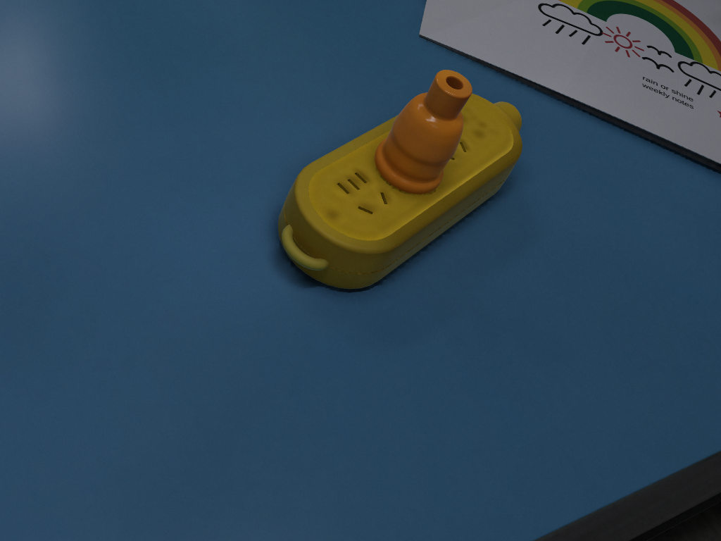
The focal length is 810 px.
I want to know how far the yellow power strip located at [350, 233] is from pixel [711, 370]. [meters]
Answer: 0.212
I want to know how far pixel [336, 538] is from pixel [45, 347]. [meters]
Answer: 0.131
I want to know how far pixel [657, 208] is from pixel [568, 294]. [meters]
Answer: 0.114
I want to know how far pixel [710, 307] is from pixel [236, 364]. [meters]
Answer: 0.277
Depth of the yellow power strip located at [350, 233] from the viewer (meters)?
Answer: 0.353
